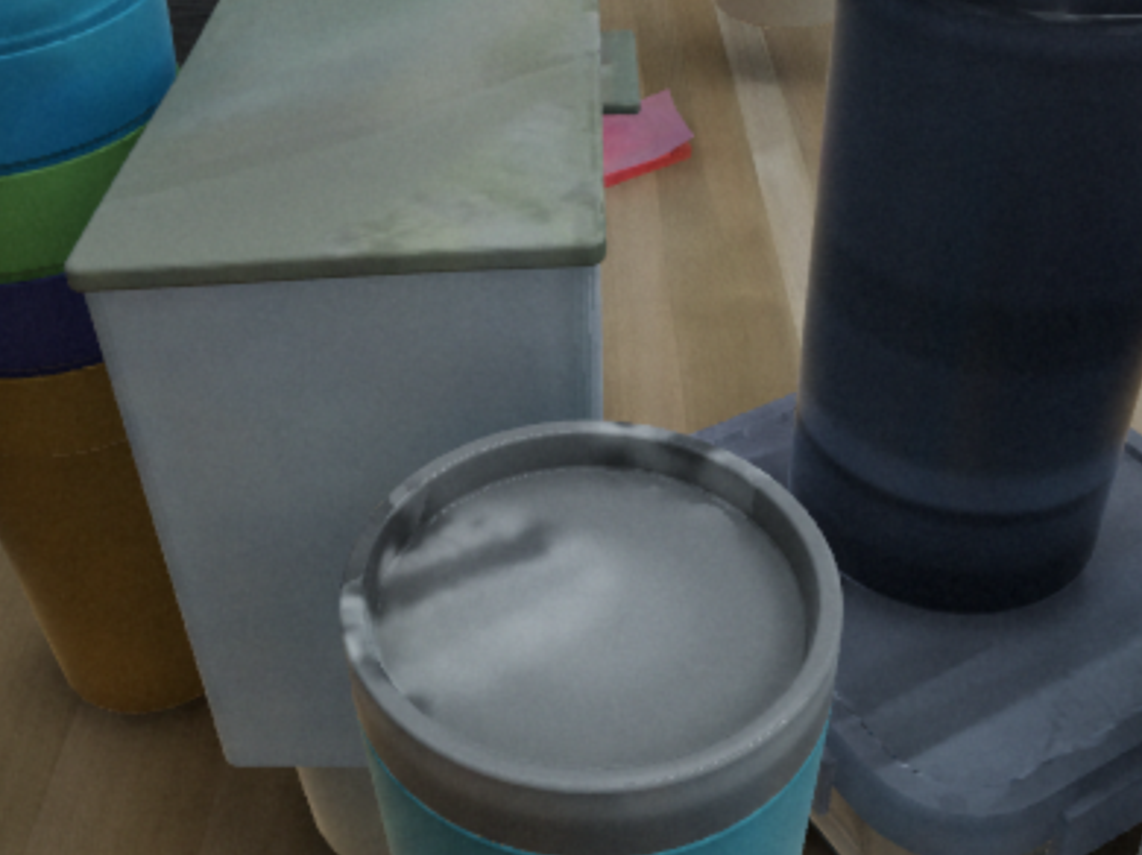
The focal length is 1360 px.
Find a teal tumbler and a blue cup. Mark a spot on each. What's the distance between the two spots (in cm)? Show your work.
Teal tumbler: pixel (604, 762), depth: about 20.4 cm
Blue cup: pixel (92, 103), depth: about 32.1 cm
Offset across the image: about 16.2 cm
Depth offset = 32.1 - 20.4 = 11.7 cm
Straight-line distance = sqrt(offset across the image^2 + depth offset^2) = sqrt(16.2^2 + 11.7^2) = 20.0 cm
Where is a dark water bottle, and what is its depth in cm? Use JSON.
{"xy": [979, 226], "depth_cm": 30.4}
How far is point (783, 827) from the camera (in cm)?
21.7
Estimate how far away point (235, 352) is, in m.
0.276
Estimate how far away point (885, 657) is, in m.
0.365
